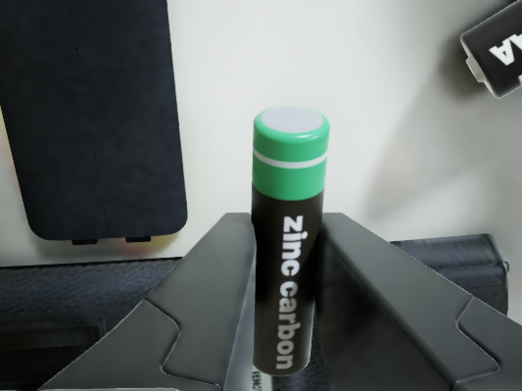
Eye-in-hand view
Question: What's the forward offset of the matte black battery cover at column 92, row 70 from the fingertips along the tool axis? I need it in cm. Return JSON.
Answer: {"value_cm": 3.8}

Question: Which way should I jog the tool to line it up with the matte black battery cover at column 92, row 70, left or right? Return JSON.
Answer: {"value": "left"}

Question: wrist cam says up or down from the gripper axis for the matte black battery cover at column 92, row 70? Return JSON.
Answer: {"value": "up"}

